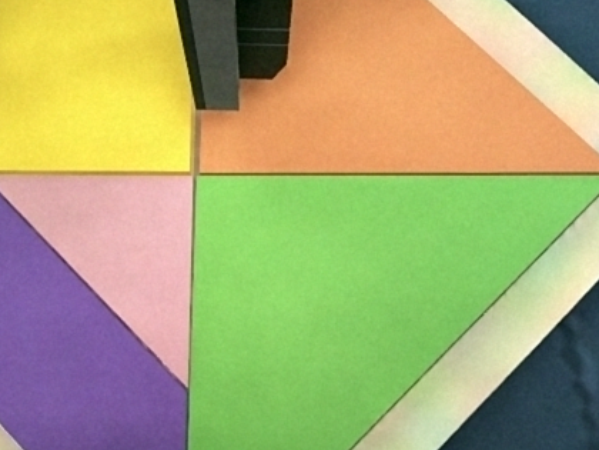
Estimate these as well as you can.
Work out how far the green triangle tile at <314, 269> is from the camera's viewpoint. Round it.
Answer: About 12 centimeters
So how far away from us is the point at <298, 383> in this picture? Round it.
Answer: About 12 centimeters
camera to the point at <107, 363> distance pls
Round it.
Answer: About 11 centimeters
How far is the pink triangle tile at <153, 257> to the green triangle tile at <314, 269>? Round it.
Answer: About 3 centimeters
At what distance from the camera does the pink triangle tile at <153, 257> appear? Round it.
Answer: About 12 centimeters
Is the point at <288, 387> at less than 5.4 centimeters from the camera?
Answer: No
